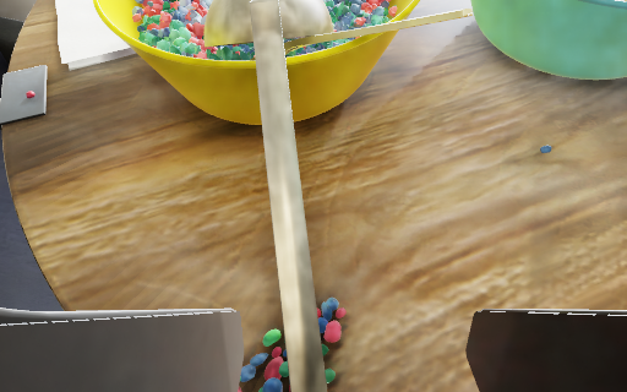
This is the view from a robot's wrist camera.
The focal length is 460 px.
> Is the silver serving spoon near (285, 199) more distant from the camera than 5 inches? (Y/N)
Y
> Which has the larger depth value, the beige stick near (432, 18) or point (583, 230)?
point (583, 230)
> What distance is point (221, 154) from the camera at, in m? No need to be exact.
0.25 meters
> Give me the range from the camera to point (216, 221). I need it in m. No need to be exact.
0.22 meters
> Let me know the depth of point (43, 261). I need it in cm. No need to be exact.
21 centimeters
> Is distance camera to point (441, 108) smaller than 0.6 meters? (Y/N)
Y
